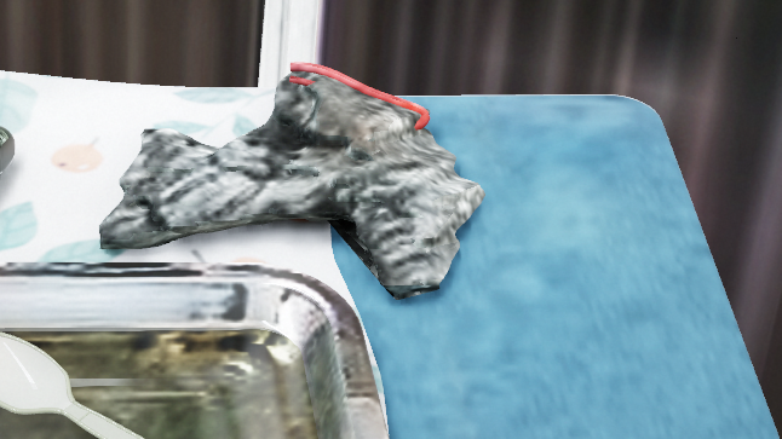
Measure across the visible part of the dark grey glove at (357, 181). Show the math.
True span ≈ 14.3 cm
Opposite edges: (141, 144), (481, 203)
Span in pixels = √((481 − 141)² + (203 − 144)²) = 345 px
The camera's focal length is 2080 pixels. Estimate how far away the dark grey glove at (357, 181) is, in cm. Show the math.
Distance = focal length × true span / span in pixels = 2080 × 14.3 / 345 = 86.2 cm
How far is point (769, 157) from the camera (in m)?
1.17
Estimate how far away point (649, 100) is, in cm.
117.7
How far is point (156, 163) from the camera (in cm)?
84.9
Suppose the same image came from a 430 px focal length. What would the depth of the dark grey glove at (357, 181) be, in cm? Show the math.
Distance = focal length × true span / span in pixels = 430 × 14.3 / 345 = 17.8 cm
